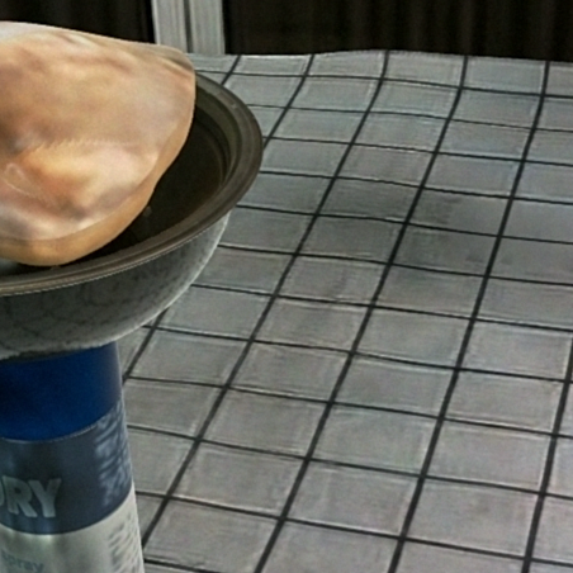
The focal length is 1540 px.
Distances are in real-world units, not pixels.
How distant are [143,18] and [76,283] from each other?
677 millimetres

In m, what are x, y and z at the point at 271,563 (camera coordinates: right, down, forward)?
(-0.005, 0.104, 0.576)

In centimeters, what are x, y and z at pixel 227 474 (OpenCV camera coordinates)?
(-2.4, 7.6, 62.1)

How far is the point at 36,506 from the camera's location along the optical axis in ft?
1.468

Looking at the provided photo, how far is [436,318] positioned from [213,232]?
331 millimetres

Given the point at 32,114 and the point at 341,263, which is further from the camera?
the point at 341,263

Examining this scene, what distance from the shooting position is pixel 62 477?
0.443m

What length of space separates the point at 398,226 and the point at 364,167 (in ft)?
0.205

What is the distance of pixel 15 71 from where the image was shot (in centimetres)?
36.5

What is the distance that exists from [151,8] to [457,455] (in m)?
0.479

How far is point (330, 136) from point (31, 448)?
1.499ft

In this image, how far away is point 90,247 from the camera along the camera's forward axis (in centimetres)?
35.8

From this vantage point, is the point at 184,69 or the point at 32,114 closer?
the point at 32,114

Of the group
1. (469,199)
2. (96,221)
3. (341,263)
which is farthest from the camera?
(469,199)

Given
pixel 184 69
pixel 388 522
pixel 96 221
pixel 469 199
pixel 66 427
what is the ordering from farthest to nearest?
pixel 469 199
pixel 388 522
pixel 66 427
pixel 184 69
pixel 96 221

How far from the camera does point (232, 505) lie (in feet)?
1.984

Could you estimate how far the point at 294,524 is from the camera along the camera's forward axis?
0.596 metres

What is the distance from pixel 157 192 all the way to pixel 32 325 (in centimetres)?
8.4

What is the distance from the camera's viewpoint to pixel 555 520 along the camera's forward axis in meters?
0.593

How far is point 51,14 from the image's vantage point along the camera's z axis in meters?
1.011

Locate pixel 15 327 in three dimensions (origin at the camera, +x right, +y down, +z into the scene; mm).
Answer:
(-65, 10, 369)

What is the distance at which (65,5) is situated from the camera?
3.298 feet

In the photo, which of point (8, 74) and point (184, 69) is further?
point (184, 69)
